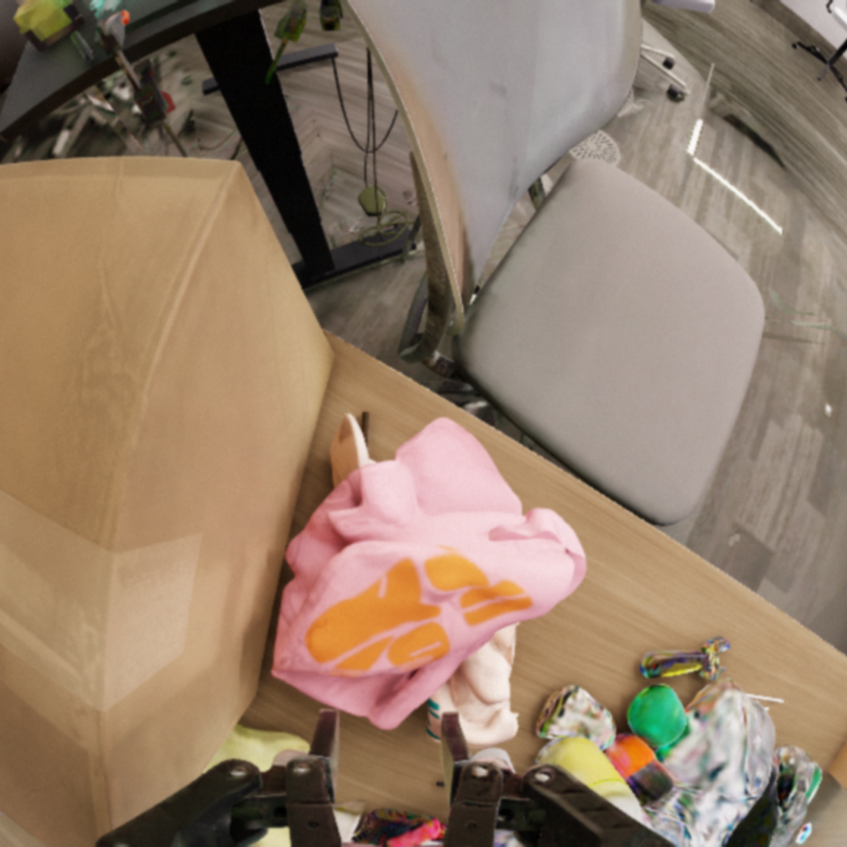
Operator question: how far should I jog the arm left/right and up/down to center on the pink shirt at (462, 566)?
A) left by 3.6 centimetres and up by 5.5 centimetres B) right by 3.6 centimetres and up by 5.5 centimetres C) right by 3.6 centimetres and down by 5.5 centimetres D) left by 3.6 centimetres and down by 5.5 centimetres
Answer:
B)
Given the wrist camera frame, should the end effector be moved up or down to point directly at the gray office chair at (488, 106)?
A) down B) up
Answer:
B)
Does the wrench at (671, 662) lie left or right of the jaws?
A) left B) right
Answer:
B)
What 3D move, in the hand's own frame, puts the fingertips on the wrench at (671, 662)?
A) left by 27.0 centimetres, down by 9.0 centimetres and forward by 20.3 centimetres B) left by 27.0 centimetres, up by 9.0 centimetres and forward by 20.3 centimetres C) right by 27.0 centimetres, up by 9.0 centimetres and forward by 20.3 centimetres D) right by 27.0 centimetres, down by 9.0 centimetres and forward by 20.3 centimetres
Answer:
D)
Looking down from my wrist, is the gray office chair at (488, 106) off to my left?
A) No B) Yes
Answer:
A)
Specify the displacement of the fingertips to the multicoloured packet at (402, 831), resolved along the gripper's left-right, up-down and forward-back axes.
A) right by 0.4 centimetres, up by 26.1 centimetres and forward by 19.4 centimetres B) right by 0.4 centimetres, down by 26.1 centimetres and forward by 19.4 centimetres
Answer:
B)
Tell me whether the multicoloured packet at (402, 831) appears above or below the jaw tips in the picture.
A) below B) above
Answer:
A)
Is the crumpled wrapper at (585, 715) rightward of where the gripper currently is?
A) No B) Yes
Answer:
B)
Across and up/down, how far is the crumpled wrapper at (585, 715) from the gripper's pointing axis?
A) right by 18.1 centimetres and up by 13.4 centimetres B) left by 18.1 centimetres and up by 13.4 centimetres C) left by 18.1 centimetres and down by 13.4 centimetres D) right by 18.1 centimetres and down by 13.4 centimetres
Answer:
D)
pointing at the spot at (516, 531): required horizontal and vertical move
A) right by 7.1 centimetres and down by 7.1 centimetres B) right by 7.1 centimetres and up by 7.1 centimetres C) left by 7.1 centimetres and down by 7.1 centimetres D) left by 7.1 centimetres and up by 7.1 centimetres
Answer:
B)
